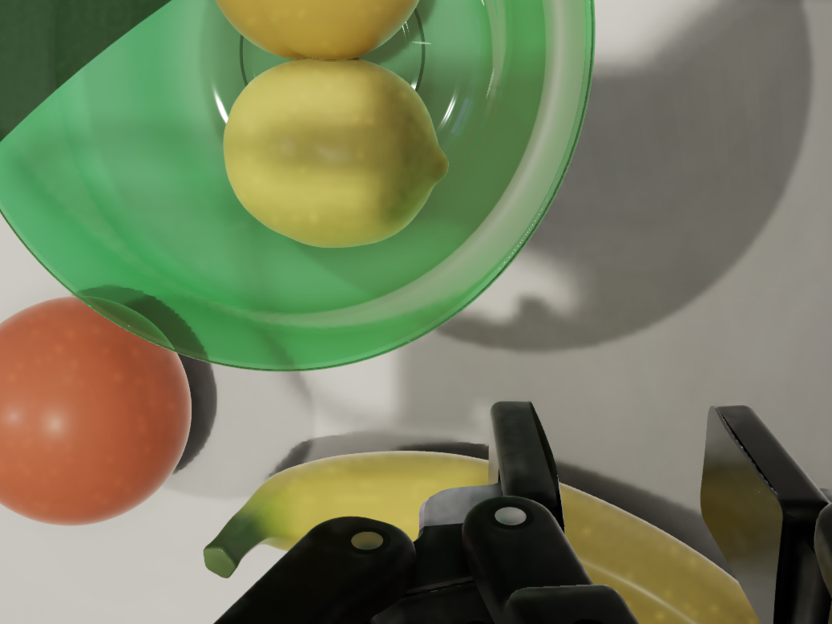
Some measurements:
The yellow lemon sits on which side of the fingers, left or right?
left

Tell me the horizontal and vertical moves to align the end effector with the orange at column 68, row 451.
133 mm to the left / 47 mm down

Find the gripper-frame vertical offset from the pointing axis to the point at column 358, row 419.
63 mm down

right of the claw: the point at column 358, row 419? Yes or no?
no

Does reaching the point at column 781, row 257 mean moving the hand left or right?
right

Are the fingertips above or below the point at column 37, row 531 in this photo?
above

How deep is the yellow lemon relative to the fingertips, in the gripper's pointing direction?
~98 mm

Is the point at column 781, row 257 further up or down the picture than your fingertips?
up

